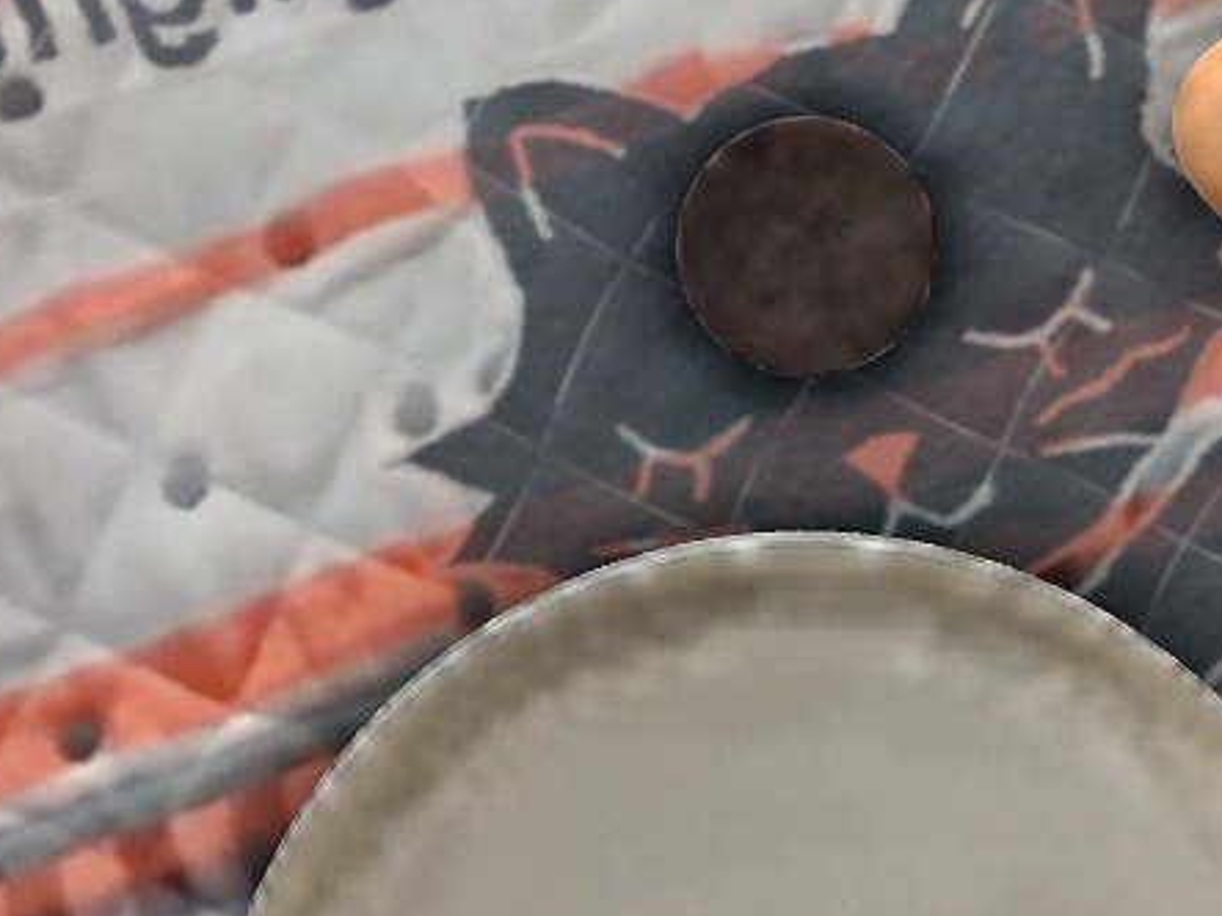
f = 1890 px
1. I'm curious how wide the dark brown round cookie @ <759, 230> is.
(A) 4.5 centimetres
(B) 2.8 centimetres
A
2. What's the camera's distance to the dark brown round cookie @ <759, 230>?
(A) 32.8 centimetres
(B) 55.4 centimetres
A
